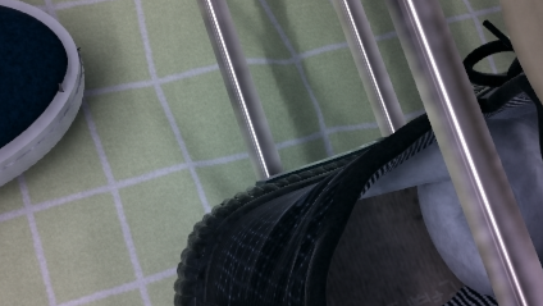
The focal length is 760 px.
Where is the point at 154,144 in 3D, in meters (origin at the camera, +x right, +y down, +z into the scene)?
(-0.057, -0.004, 0.370)

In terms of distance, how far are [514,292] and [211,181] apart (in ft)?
0.725

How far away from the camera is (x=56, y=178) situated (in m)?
0.356

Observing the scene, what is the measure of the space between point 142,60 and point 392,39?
0.140 m

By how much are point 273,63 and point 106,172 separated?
0.330 ft

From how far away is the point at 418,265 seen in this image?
0.287 meters

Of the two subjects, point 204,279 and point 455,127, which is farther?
point 204,279

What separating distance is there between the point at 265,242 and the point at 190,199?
0.434 feet

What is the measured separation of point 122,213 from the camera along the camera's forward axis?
0.360 m

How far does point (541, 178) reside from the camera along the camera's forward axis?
24.3 cm

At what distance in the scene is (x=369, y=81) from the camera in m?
0.336

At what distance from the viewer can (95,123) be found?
36.7 cm

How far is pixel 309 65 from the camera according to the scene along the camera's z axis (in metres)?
0.407

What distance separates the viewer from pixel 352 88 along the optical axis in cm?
41.0

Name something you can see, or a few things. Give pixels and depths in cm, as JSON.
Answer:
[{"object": "metal shoe rack", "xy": [520, 281], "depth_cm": 16.7}]

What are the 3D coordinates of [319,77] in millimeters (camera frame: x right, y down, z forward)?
(26, -40, 407)

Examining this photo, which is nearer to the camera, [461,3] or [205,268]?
[205,268]

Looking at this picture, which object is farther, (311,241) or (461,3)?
(461,3)
